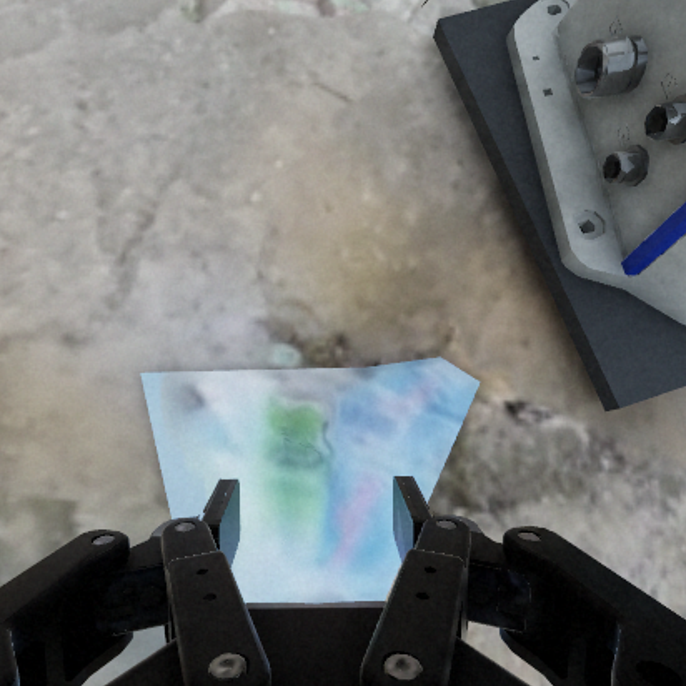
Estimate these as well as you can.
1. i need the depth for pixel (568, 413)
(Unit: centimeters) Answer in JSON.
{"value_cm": 26.4}
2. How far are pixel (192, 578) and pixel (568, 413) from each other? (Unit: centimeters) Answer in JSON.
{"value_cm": 22.5}
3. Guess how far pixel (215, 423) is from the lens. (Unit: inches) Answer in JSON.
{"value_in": 9.9}
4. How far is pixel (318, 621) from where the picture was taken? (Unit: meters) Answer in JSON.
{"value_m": 0.091}
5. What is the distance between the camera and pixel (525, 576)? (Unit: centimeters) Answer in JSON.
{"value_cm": 11.5}
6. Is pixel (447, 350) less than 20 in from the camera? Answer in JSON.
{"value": true}
